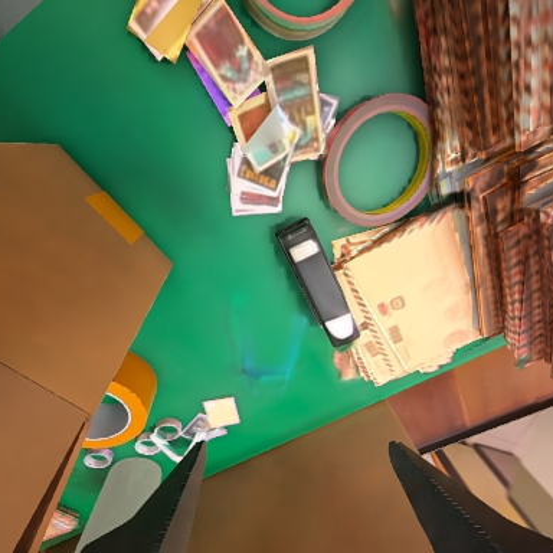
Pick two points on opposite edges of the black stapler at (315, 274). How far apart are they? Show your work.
Real span ≈ 12.9 cm
Edges: (290, 224), (352, 348)
Span in the image = √((352 - 290)² + (348 - 224)²) = 139 px
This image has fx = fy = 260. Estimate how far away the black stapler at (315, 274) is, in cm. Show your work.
Depth = focal length × real span / span in the image = 260 × 12.9 / 139 = 24.1 cm
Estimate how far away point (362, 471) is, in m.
0.317
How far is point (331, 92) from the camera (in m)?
0.192
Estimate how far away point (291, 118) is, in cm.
18.8
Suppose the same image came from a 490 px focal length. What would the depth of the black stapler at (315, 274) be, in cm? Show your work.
Depth = focal length × real span / span in the image = 490 × 12.9 / 139 = 45.5 cm
